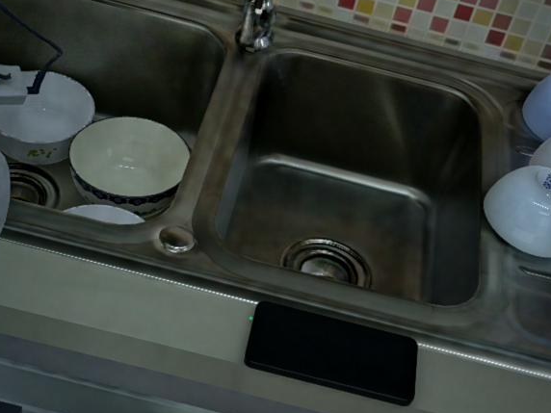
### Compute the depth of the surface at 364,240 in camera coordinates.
126.1 cm

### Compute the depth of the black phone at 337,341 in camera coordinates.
87.1 cm

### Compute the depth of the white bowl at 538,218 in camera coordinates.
101.2 cm

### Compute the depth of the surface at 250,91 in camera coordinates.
113.7 cm

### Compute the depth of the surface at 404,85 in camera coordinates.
123.1 cm

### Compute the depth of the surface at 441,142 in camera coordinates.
127.1 cm

